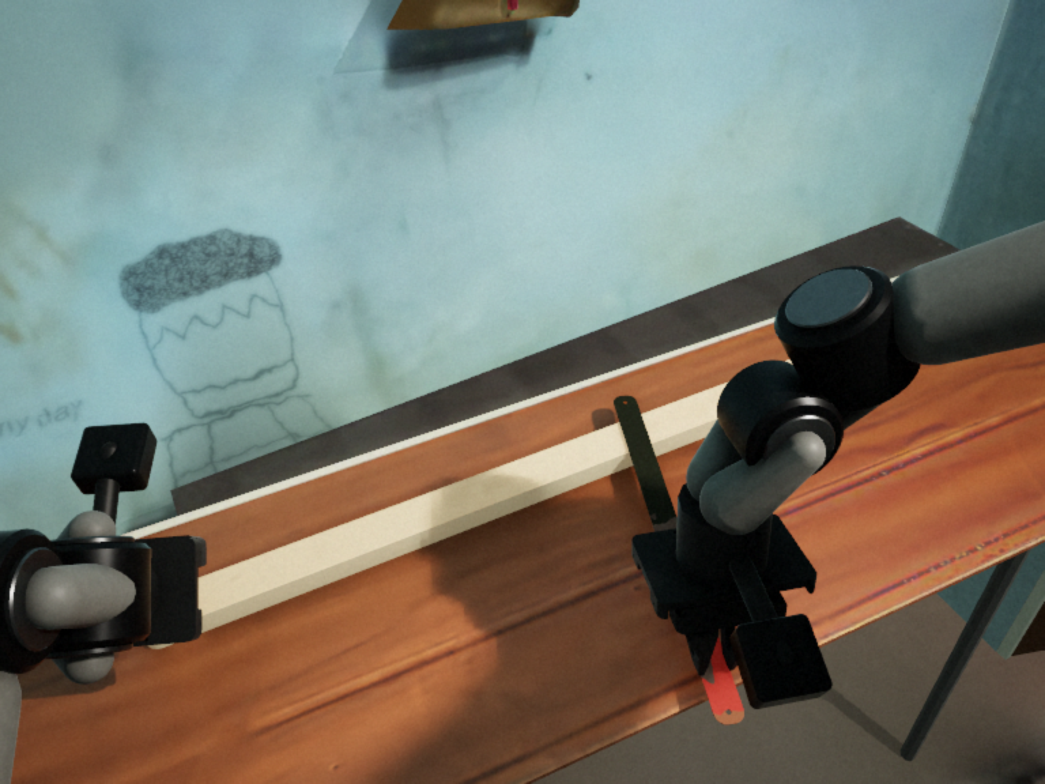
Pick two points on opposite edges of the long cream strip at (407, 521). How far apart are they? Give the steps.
True size ≈ 3.9 cm
Edges: (401, 503), (418, 548)
Size in the image = sqrt((418 - 401)^2 + (548 - 503)^2) = 48 px
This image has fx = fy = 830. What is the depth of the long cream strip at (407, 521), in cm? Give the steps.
Depth = focal length * true size / size in the image = 830 * 3.9 / 48 = 67.4 cm
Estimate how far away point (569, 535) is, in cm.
68.4
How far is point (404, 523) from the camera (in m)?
0.666
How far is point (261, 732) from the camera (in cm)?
57.6
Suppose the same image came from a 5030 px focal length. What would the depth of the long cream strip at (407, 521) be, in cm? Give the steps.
Depth = focal length * true size / size in the image = 5030 * 3.9 / 48 = 408.7 cm
